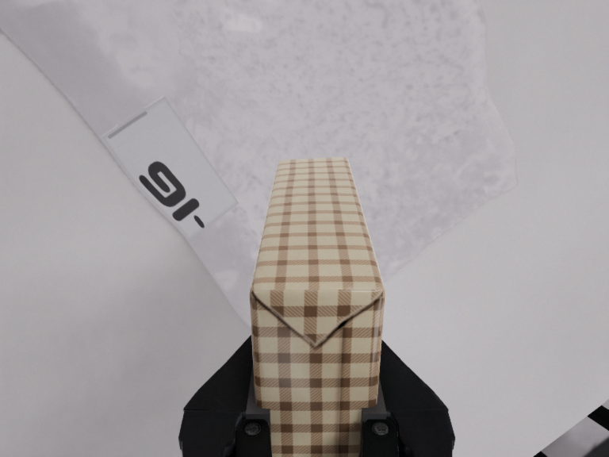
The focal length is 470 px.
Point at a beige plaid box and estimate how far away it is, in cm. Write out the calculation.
Pixel: (332, 366)
Edge pixels: (249, 307), (383, 307)
Span in pixels = 383 - 249 = 134 px
Physical span ≈ 3.0 cm
Depth = focal length × physical span / span in pixels = 470 × 3.0 / 134 = 10.5 cm
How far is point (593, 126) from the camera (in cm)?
37.1
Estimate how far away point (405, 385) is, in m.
0.127
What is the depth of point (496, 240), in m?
0.360
